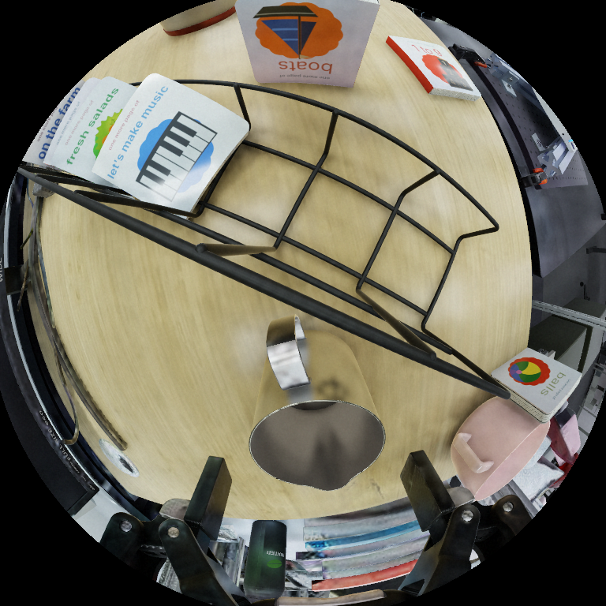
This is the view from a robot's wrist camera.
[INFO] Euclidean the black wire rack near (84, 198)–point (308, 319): 15 centimeters
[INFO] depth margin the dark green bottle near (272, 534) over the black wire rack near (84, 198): 22 centimeters
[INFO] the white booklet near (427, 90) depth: 12 centimeters
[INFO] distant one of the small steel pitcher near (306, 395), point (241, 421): point (241, 421)
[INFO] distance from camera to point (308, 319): 16 centimeters
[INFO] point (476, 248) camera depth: 15 centimeters
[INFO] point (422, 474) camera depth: 6 centimeters
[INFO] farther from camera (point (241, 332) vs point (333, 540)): point (333, 540)
